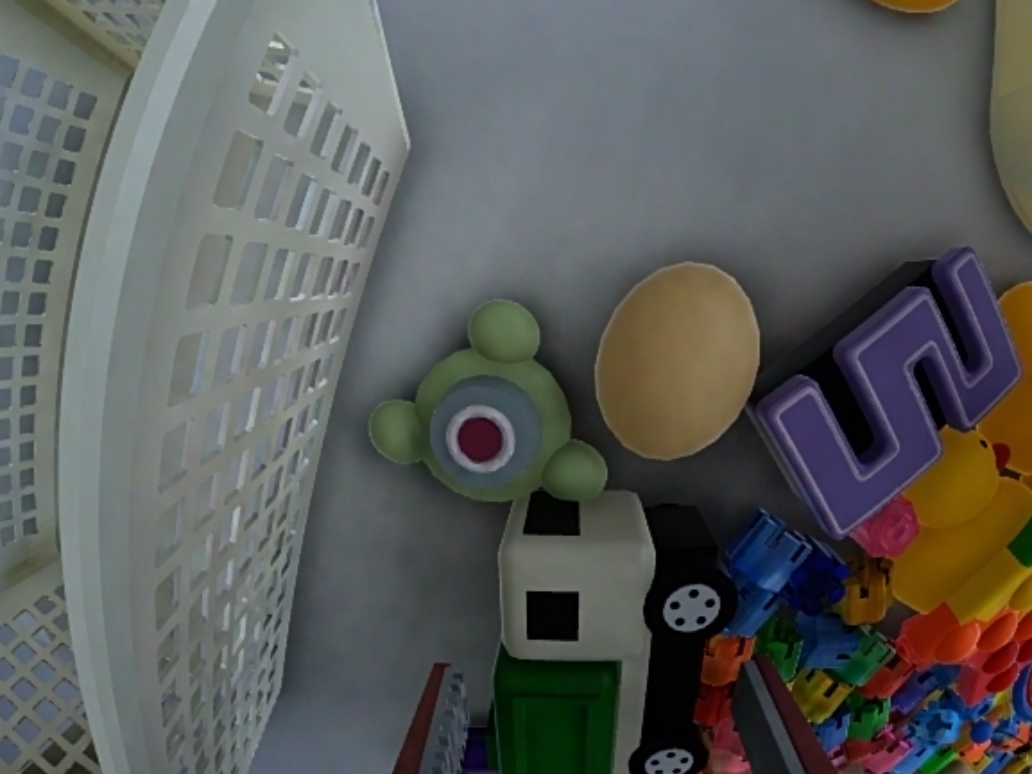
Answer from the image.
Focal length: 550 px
The estimated width of the beige toy egg at x=696, y=357 is 34 millimetres.
Looking at the beige toy egg at x=696, y=357 and the cream mesh basket at x=232, y=334, the one further back is the cream mesh basket.
